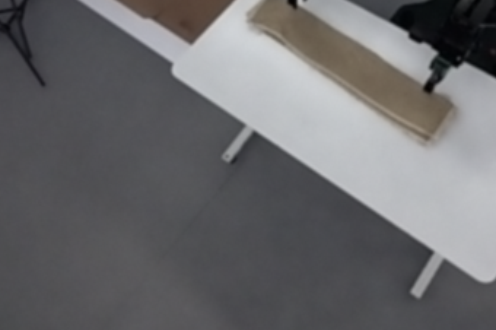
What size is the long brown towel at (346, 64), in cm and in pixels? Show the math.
Actual size ≈ 77.9 cm
Edge pixels: (255, 5), (444, 128)
Size in the image = sqrt((444 - 255)^2 + (128 - 5)^2) = 225 px
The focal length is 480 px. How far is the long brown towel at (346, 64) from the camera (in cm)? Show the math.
Distance = focal length * actual size / size in the image = 480 * 77.9 / 225 = 166.2 cm
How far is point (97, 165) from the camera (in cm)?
237.6
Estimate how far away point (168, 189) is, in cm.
229.9
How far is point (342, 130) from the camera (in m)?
1.515
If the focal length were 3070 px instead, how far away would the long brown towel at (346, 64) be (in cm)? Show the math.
Distance = focal length * actual size / size in the image = 3070 * 77.9 / 225 = 1062.9 cm
